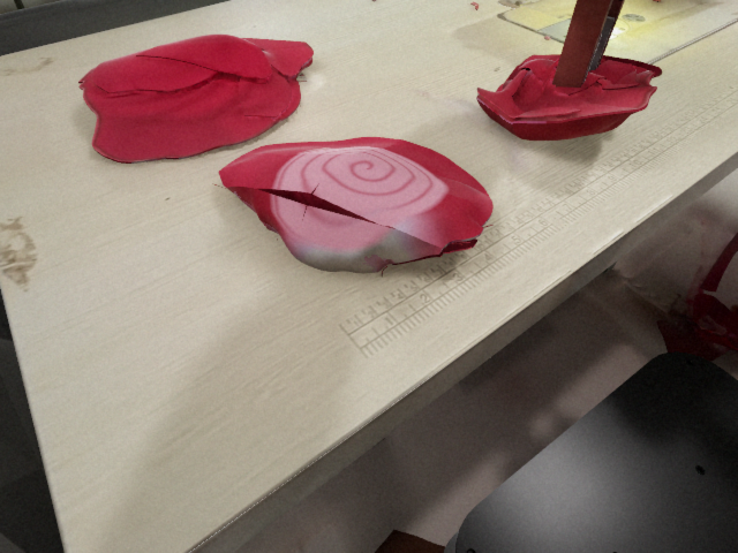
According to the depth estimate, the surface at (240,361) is 222mm from the camera.
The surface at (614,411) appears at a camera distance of 679mm.
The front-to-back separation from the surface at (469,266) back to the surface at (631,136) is 86mm.
